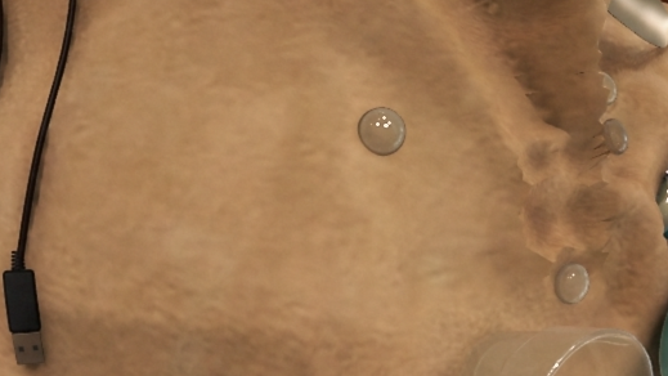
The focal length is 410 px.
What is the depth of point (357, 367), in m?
0.134
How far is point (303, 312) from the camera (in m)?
0.133
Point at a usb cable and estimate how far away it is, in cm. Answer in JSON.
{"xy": [27, 314], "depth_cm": 11.2}
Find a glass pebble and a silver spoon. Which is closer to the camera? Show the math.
Glass pebble: at (380, 128), depth ≈ 14.2 cm
Silver spoon: at (633, 9), depth ≈ 18.1 cm
Depths: 14.2 < 18.1
Answer: glass pebble
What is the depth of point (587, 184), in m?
0.154
